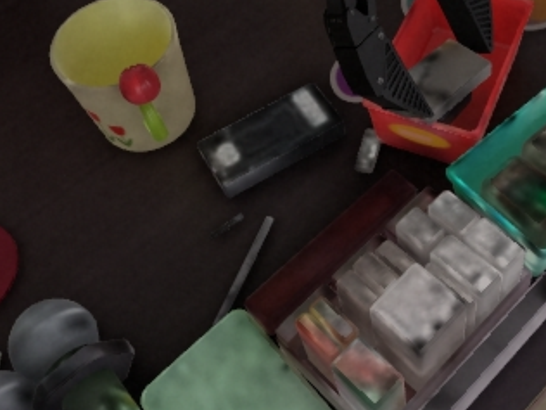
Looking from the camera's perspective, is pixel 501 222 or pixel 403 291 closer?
pixel 403 291

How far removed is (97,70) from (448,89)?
0.973 ft

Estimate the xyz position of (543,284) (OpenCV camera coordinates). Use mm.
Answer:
(170, 50, 475)

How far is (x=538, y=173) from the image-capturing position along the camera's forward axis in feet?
1.708

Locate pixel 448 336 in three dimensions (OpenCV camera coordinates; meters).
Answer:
(0.104, 0.077, 0.454)

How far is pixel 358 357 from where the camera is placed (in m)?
0.451

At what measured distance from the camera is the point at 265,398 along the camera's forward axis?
48.4 cm

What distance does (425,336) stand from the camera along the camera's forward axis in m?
0.439

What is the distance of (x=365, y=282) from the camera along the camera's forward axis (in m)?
0.476

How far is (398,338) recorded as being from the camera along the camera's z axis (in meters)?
0.445

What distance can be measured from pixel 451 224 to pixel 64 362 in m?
0.255

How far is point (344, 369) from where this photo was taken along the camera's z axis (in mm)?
449

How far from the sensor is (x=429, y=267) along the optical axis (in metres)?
0.475

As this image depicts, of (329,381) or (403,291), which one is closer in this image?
(403,291)

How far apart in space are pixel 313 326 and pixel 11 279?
0.834ft

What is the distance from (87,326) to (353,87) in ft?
0.764
